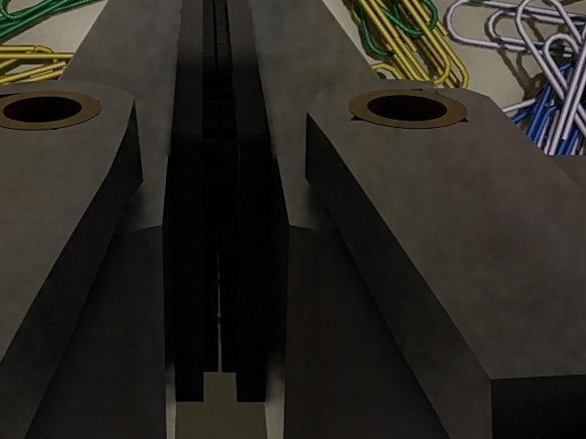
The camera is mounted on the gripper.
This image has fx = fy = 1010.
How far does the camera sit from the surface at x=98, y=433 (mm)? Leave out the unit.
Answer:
53
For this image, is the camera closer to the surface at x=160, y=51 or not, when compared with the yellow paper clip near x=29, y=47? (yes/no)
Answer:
yes
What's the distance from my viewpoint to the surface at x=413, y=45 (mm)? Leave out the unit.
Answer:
161
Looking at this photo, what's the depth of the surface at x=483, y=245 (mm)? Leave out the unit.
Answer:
38
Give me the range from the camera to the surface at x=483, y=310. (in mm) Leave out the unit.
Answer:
34
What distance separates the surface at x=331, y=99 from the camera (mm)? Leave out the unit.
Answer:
53
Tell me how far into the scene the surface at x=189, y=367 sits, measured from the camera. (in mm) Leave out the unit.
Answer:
70
